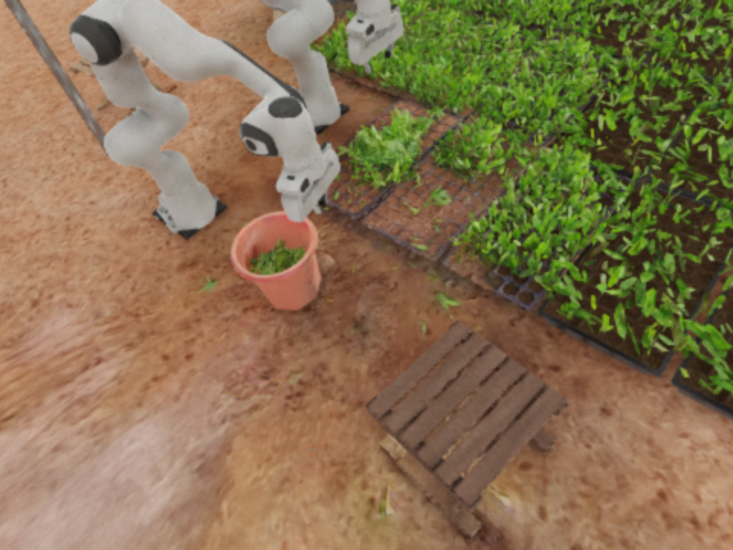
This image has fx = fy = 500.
Q: Is it the wooden stool at [434, 472] or the seedling tray at [559, 208] that's farther from the camera?
A: seedling tray
Q: What's the depth to the orange plastic pot at [290, 294] in millimetres?
A: 1276
Q: Could you figure out which of pixel [382, 171] and pixel [524, 376] is farther away?
A: pixel [382, 171]
Q: Report the depth value at pixel [272, 3]. Measure in millimetres.
A: 1572
Q: Please estimate how far the orange plastic pot at [290, 294] lies from the seedling tray at [559, 208]. Measure in millimetres.
A: 748
Q: Would pixel [555, 321] be farther from the viewpoint than pixel [469, 443]? (yes/no)
A: Yes.
Q: What's the distance to pixel [373, 404] from the camera position in millimetres?
A: 926
